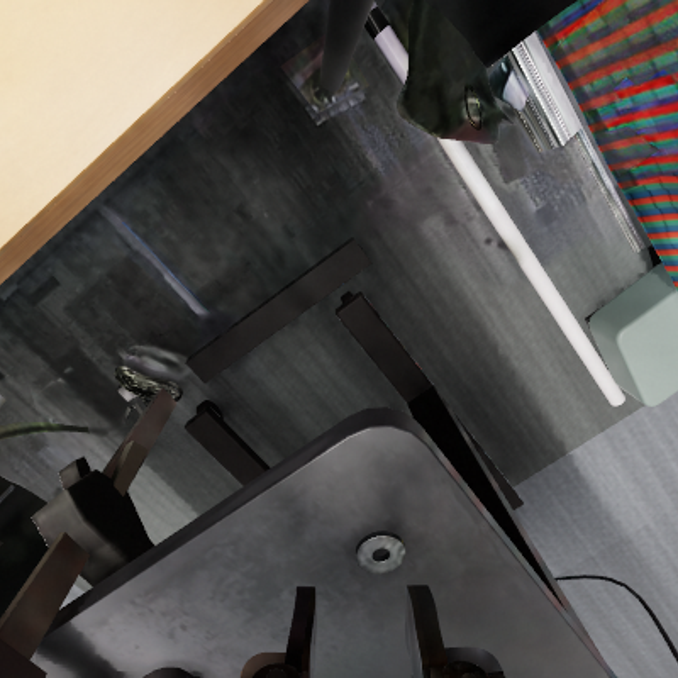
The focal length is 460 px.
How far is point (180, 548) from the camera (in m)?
0.19
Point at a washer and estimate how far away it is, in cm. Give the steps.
Position in the image: (390, 560)
Opposite edges: (355, 552), (405, 552)
Size in pixels = 405 - 355 = 50 px
True size ≈ 2.0 cm
Distance = focal length × true size / size in pixels = 460 × 2.0 / 50 = 18.4 cm
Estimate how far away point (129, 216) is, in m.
0.95
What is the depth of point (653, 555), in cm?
131.5
